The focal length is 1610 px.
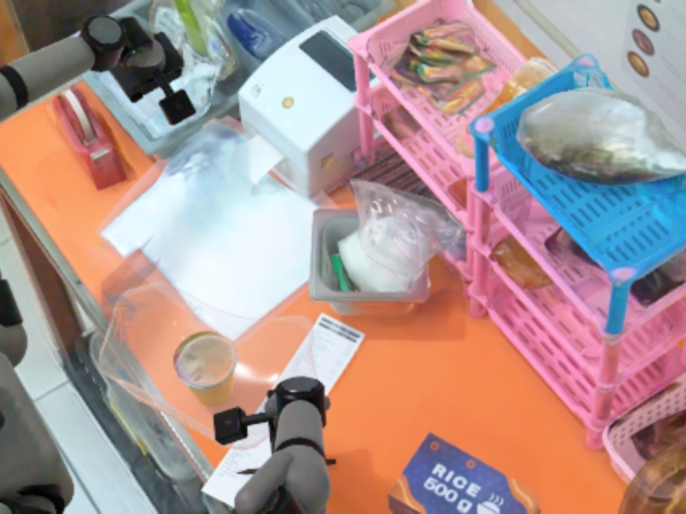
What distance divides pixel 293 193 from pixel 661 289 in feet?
2.235

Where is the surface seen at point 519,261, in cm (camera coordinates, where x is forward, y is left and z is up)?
(226.3, -24.9, -0.6)

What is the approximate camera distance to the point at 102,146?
8.405 feet

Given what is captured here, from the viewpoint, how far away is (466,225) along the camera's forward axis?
2.303 meters

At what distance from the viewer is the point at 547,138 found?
2.053 meters

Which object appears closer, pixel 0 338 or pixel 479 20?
pixel 0 338

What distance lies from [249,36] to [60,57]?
466 millimetres

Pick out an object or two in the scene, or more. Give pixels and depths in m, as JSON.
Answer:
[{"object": "drink cup", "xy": [200, 354], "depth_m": 2.325}, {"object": "pink stacking rack", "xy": [561, 355], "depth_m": 2.395}]

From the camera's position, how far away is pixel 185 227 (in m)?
2.535

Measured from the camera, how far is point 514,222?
2203 mm

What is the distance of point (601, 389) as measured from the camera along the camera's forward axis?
2153mm

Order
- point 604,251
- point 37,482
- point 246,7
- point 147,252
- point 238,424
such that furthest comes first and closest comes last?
point 246,7 > point 147,252 > point 238,424 > point 604,251 > point 37,482

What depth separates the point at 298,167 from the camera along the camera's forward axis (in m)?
2.514

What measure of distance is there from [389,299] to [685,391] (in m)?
0.447

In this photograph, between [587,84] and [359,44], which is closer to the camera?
[587,84]

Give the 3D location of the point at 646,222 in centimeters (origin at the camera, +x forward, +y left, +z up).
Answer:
(202.9, -38.4, 4.4)

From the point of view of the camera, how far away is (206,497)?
2.838 metres

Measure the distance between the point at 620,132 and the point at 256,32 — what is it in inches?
30.63
